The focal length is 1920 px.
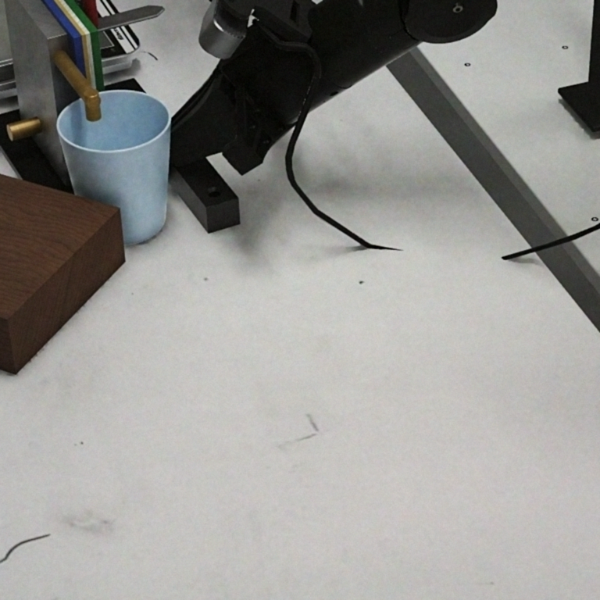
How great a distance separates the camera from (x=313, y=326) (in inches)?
47.82

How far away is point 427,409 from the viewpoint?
45.22 inches

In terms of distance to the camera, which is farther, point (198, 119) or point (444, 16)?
point (198, 119)

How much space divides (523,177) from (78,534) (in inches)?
17.74

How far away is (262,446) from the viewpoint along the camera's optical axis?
44.39 inches

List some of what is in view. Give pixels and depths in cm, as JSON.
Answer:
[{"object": "green plate", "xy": [83, 18], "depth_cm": 127.7}, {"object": "blue plate", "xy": [73, 42], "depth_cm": 126.1}]

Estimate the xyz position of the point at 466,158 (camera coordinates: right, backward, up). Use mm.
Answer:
(234, -2695, 199)

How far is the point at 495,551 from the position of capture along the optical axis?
41.50 inches

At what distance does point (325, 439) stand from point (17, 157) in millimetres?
370

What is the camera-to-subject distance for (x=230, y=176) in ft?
4.43

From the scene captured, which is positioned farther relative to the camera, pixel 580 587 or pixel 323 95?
pixel 323 95

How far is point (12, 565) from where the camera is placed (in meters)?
1.06

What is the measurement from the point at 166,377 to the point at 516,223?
1.45 m

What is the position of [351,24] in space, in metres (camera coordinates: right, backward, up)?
(0.033, -1.201, 0.172)

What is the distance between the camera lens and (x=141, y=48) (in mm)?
1495

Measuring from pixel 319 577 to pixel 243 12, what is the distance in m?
0.36

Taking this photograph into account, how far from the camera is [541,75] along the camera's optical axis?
4.784 feet

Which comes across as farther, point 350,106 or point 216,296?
point 350,106
